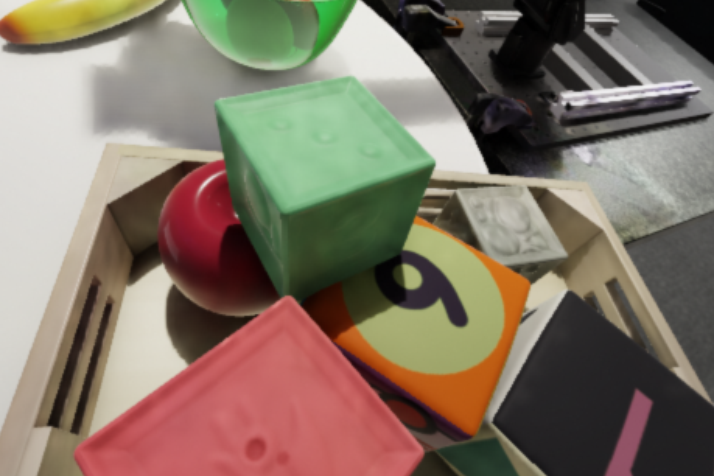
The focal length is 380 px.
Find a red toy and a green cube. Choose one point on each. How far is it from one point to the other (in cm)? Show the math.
Red toy: at (251, 405), depth ≈ 9.0 cm
Green cube: at (316, 185), depth ≈ 11.0 cm
Difference in the image plane ≈ 5.6 cm
Depth difference = 11.0 - 9.0 = 2.0 cm
Total distance = √(difference in the image plane² + depth difference²) = √(5.6² + 2.0²) = 5.9 cm
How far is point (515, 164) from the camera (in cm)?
46.9
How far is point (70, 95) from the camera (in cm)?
26.5
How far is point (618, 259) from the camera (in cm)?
23.6
